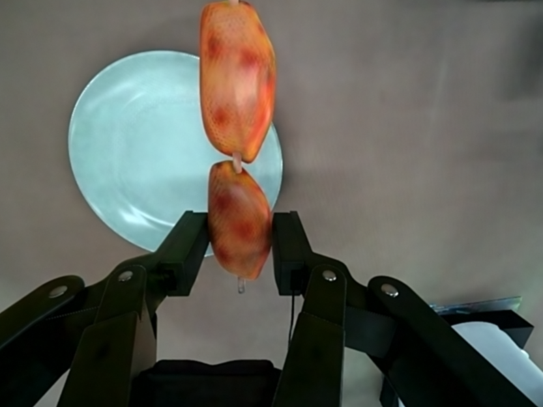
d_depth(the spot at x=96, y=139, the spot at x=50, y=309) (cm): 12
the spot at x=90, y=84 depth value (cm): 15
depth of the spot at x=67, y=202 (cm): 21
